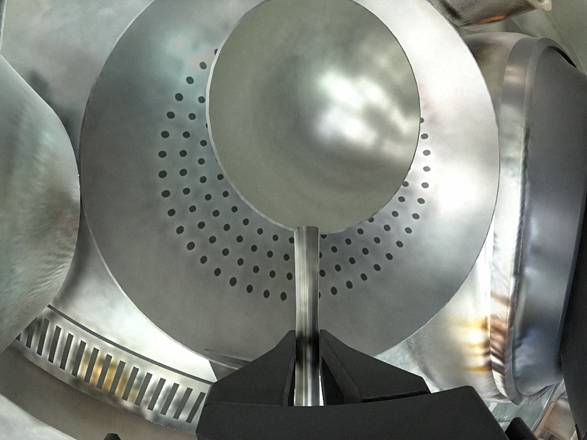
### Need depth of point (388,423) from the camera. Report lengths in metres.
0.052 m.

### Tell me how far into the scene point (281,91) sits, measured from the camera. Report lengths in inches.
6.4 in.

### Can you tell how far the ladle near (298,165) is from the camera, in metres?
0.174 m.

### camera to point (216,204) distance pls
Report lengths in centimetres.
20.0 cm.

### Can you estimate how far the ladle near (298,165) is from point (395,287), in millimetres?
114 mm.

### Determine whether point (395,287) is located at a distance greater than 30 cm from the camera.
No.

